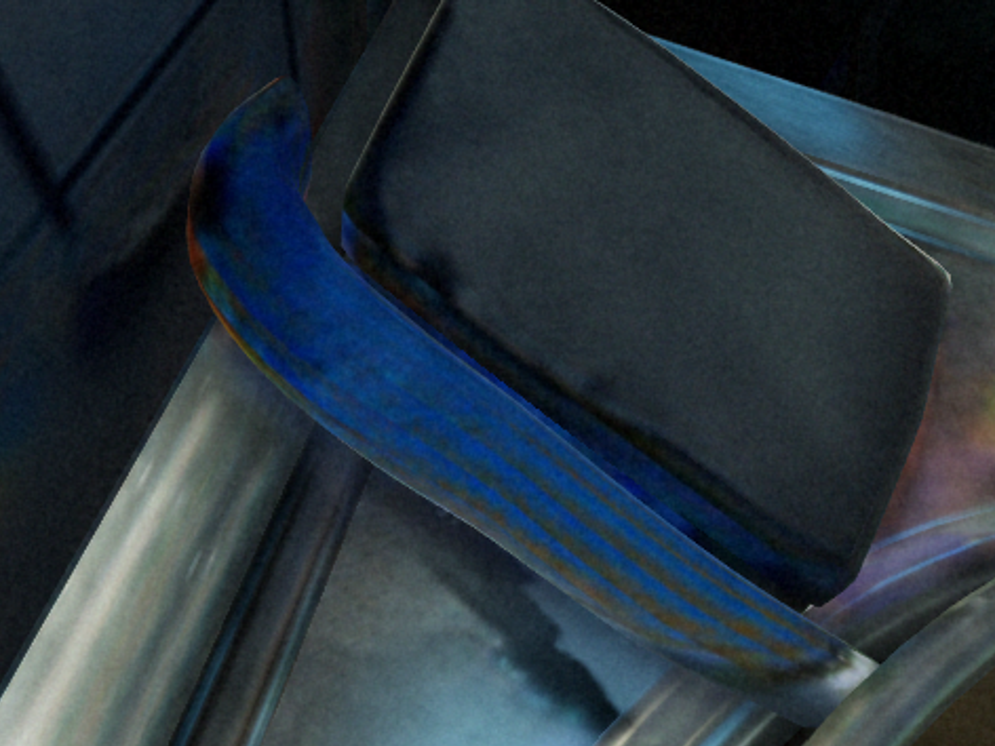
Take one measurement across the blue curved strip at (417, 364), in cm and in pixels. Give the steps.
Real size ~ 14.5 cm
Edge pixels: (202, 150), (759, 705)
Size in the image = sqrt((759 - 202)**2 + (705 - 150)**2) = 786 px
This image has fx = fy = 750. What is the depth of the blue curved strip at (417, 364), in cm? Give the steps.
Depth = focal length * real size / size in the image = 750 * 14.5 / 786 = 13.8 cm
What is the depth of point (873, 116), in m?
0.235
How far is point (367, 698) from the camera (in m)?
0.144
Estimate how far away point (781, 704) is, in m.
0.133
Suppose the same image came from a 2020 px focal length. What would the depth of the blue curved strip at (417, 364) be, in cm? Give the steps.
Depth = focal length * real size / size in the image = 2020 * 14.5 / 786 = 37.3 cm
